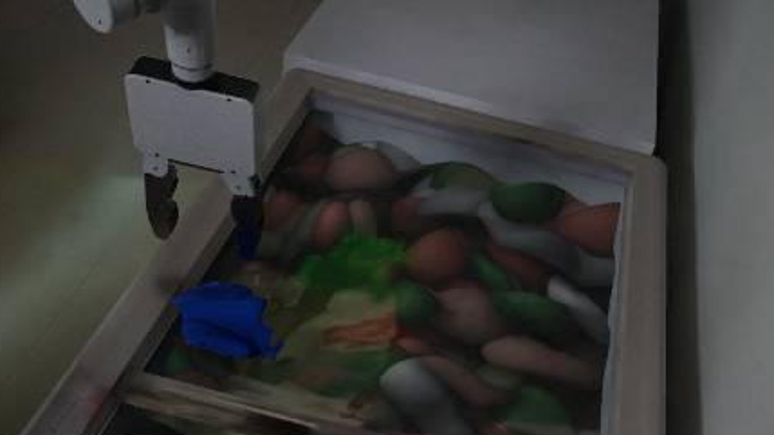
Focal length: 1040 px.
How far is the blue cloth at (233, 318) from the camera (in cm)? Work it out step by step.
True size ≈ 11.3 cm
Edges: (184, 335), (265, 308)
Size in pixels = √((265 - 184)² + (335 - 308)²) = 85 px
Distance = focal length · true size / size in pixels = 1040 · 11.3 / 85 = 138.3 cm
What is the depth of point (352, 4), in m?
2.344
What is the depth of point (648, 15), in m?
2.625
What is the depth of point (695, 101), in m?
2.316
